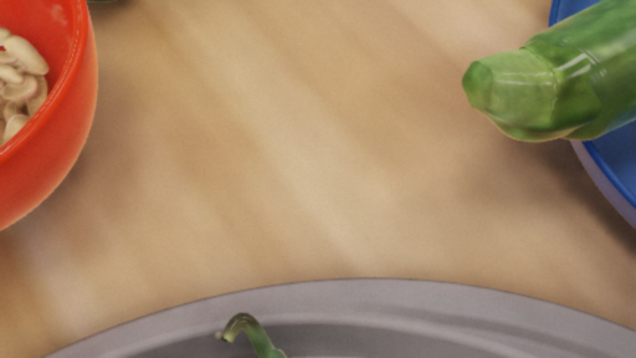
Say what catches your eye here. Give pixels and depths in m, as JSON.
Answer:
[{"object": "dark green vegetable", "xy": [260, 336], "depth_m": 0.162}, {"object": "peanut", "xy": [34, 62], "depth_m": 0.212}]

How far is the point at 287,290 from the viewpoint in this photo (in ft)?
0.596

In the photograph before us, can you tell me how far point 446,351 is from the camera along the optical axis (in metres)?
0.178

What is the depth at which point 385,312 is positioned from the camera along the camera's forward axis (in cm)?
18.0

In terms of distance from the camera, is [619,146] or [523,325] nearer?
[523,325]

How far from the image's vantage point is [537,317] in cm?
17.7

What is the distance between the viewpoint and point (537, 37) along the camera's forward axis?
177 millimetres

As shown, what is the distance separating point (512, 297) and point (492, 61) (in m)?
0.067

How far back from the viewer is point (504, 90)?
0.162 meters

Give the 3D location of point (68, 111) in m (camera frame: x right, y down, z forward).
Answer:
(-0.066, -0.018, 0.168)

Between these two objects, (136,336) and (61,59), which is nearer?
(136,336)

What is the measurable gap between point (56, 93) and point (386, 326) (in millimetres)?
108

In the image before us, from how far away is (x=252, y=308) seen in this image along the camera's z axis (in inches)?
7.05

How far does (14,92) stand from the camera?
209mm

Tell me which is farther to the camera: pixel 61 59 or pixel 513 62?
pixel 61 59

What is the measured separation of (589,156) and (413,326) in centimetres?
7.5

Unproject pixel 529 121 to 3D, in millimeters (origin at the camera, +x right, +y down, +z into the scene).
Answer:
(56, -15, 167)

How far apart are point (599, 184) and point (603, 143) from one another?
0.022m
